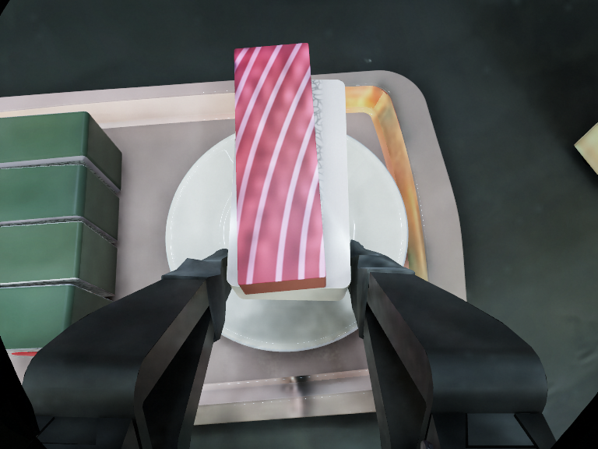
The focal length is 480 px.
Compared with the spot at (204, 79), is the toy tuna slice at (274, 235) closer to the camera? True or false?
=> true
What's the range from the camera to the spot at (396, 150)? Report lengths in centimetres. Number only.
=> 21.3
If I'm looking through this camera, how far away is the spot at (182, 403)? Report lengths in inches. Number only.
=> 4.7
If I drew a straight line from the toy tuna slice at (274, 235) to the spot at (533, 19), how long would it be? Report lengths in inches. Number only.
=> 7.8
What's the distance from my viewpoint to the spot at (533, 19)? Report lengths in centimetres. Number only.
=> 24.3
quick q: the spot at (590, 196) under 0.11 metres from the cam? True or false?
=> false
